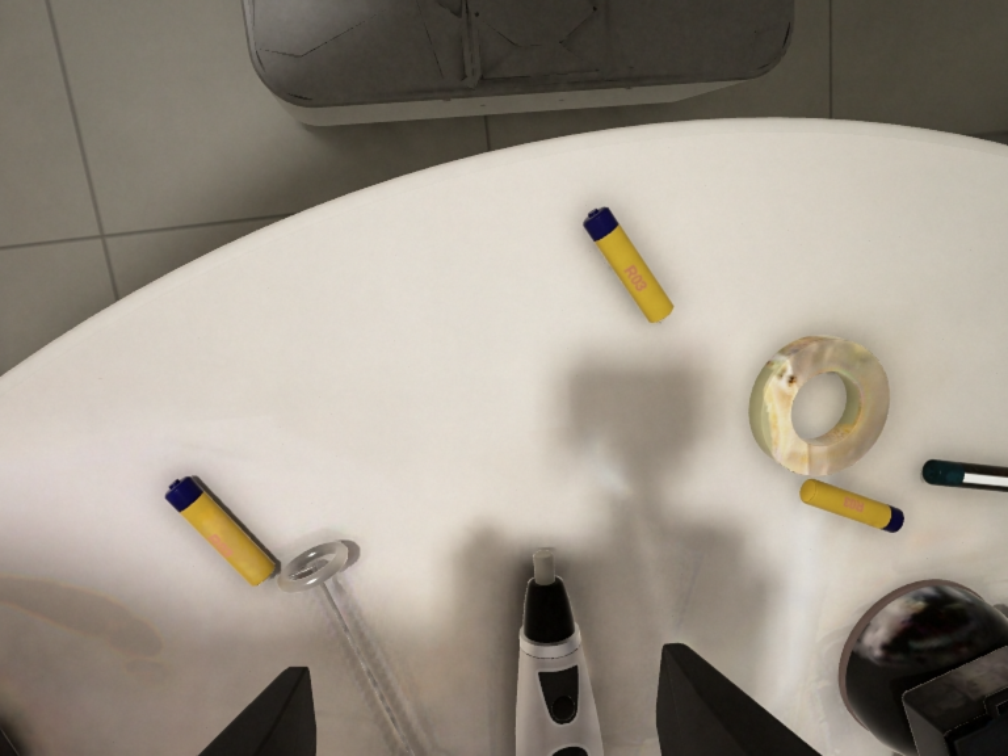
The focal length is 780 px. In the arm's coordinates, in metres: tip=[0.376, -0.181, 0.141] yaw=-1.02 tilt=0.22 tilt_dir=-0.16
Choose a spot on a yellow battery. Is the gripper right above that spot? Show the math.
Yellow battery: pixel (658, 299)
Spot straight below the gripper: (409, 406)
Gap right in the image: about 0.081 m
Gap up in the image: about 0.034 m
Image right, in the arm's axes = (cos(yaw), sin(yaw)) = (cos(-1.02), sin(-1.02)) = (0.523, -0.852)
Image up, in the arm's axes = (-sin(yaw), cos(yaw)) = (0.852, 0.523)
Move = gap right * image right + gap up * image up = 0.081 * (0.523, -0.852) + 0.034 * (0.852, 0.523) = (0.071, -0.051) m
Goal = tip + move = (0.376, -0.181) + (0.071, -0.051) = (0.447, -0.232) m
Length of the move = sqrt(0.071^2 + (-0.051)^2) = 0.087 m
Lined up (within 0.02 m)? 0.087 >= 0.02, so no
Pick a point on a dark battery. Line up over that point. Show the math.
Dark battery: pixel (974, 479)
Spot straight below the gripper: (409, 406)
Gap right in the image: about 0.209 m
Gap up in the image: about -0.037 m
Image right, in the arm's axes = (cos(yaw), sin(yaw)) = (cos(-1.02), sin(-1.02)) = (0.523, -0.852)
Image up, in the arm's axes = (-sin(yaw), cos(yaw)) = (0.852, 0.523)
Move = gap right * image right + gap up * image up = 0.209 * (0.523, -0.852) + (-0.037) * (0.852, 0.523) = (0.078, -0.197) m
Goal = tip + move = (0.376, -0.181) + (0.078, -0.197) = (0.454, -0.378) m
Length of the move = sqrt(0.078^2 + (-0.197)^2) = 0.212 m
Lined up before the move (within 0.02 m)? 0.212 >= 0.02, so no
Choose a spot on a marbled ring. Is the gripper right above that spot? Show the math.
Marbled ring: pixel (785, 382)
Spot straight below the gripper: (409, 406)
Gap right in the image: about 0.128 m
Gap up in the image: about 0.004 m
Image right, in the arm's axes = (cos(yaw), sin(yaw)) = (cos(-1.02), sin(-1.02)) = (0.523, -0.852)
Image up, in the arm's axes = (-sin(yaw), cos(yaw)) = (0.852, 0.523)
Move = gap right * image right + gap up * image up = 0.128 * (0.523, -0.852) + 0.004 * (0.852, 0.523) = (0.070, -0.107) m
Goal = tip + move = (0.376, -0.181) + (0.070, -0.107) = (0.446, -0.288) m
Length of the move = sqrt(0.070^2 + (-0.107)^2) = 0.128 m
Lined up (within 0.02 m)? 0.128 >= 0.02, so no
